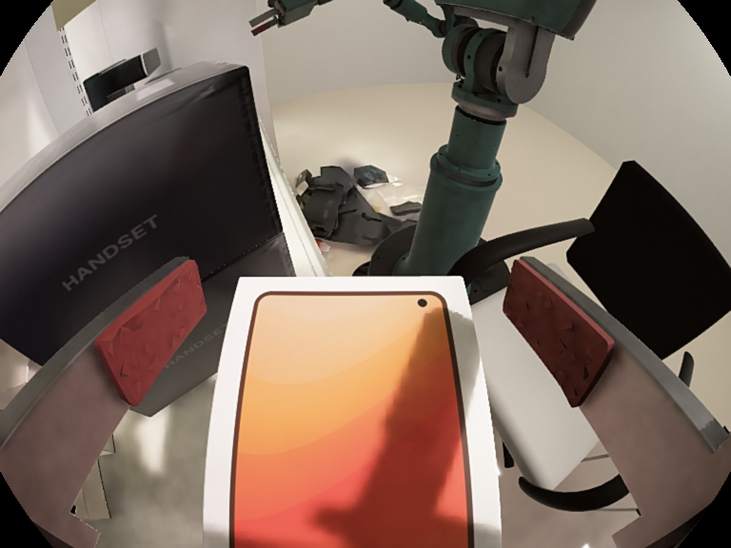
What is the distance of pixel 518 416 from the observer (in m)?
0.466

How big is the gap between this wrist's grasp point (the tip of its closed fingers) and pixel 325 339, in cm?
2.1

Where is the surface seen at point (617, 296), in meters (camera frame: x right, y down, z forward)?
(0.639, 0.057, 0.527)

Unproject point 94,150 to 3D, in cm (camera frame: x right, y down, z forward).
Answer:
(-9.9, -4.5, 6.4)

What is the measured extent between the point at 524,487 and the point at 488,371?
0.265 m

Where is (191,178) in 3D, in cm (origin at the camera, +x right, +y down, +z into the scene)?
(-7.5, -4.1, 10.4)

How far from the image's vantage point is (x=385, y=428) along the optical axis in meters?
0.068

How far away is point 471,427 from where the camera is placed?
0.223 feet

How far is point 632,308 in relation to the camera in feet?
1.597

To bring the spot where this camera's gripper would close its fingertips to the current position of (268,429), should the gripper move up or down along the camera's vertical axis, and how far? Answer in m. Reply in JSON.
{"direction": "down", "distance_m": 0.039}

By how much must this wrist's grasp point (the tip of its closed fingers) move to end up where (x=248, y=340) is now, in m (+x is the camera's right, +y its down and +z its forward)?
(-0.033, 0.017, 0.009)

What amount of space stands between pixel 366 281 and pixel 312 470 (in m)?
0.062

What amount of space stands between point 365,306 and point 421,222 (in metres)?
0.597

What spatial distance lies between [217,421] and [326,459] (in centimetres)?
3.3

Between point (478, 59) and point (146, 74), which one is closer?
point (478, 59)

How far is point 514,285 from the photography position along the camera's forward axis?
0.233 ft

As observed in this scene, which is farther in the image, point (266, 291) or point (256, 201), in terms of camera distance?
point (256, 201)

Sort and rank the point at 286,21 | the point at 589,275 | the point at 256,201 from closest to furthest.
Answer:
the point at 256,201 < the point at 286,21 < the point at 589,275

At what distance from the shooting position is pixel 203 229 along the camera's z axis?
0.124 meters

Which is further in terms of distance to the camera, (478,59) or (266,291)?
(478,59)

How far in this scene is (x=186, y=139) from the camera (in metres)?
0.090

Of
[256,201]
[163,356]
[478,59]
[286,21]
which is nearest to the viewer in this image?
[163,356]

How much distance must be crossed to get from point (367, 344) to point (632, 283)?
752mm

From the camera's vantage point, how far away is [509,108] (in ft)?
1.240

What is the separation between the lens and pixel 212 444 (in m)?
0.062

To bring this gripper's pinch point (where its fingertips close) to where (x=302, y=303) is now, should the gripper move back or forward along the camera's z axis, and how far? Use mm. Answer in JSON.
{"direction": "forward", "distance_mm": 17}

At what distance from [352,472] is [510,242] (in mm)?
495
